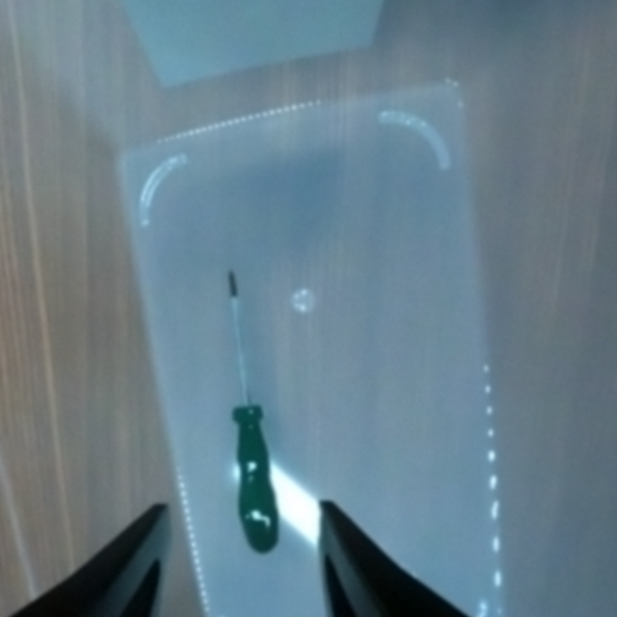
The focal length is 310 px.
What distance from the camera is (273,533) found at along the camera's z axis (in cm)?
12.6

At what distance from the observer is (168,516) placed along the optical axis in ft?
0.23

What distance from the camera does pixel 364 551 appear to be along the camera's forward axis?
0.06m

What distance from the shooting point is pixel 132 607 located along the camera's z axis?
53mm

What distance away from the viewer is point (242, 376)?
139mm

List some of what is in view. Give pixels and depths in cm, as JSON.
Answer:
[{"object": "green-handled screwdriver", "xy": [252, 467], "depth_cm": 12.8}]

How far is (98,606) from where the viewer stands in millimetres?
35
